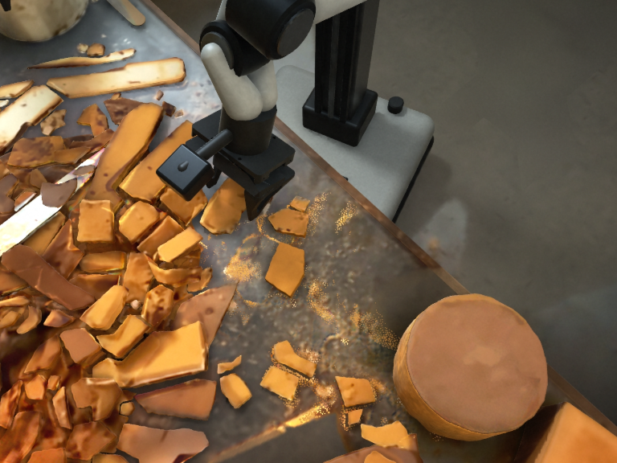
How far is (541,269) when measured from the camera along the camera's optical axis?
59.20 inches

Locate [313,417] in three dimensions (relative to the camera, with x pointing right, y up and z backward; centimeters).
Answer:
(0.5, -19.5, -57.3)

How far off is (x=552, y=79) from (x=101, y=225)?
1601mm

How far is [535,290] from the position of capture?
1479mm

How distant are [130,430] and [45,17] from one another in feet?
1.907

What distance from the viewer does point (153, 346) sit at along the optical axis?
0.584 meters

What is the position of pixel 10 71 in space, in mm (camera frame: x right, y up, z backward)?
(-431, 231, -767)

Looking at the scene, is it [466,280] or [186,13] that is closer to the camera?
[466,280]

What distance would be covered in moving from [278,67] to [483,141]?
0.689 metres

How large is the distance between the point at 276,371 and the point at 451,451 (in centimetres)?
19.3

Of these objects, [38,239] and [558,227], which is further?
[558,227]

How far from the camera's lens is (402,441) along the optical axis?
518 millimetres

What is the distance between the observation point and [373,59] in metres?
1.806

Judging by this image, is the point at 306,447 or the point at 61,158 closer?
the point at 306,447

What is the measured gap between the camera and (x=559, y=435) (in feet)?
1.617

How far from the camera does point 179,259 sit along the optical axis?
62.6 centimetres

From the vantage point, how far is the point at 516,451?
1.840ft
